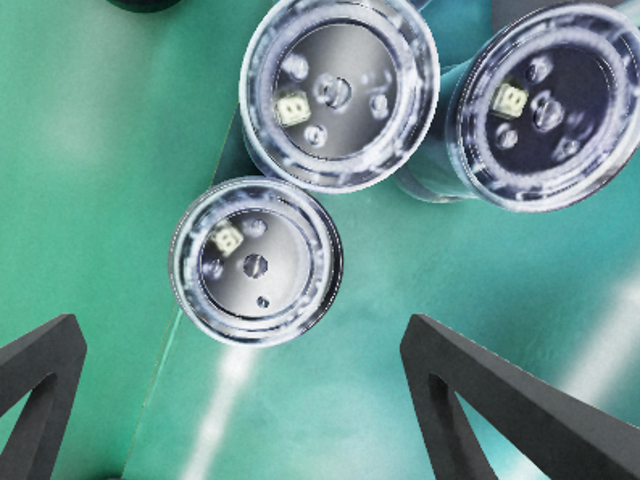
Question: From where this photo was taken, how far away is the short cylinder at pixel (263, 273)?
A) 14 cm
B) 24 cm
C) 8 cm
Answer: A

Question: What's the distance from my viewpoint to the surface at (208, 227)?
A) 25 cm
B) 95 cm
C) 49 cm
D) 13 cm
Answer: D

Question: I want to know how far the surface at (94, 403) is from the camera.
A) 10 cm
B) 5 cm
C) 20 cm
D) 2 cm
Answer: C

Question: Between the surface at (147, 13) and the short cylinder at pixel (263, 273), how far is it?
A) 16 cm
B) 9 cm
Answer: A

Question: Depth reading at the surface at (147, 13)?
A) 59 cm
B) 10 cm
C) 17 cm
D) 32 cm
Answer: C

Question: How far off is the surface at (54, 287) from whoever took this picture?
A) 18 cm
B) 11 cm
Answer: A

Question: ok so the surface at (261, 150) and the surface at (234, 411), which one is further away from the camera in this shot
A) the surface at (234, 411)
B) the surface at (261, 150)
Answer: A

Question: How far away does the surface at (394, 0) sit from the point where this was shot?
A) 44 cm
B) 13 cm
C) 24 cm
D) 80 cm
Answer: B

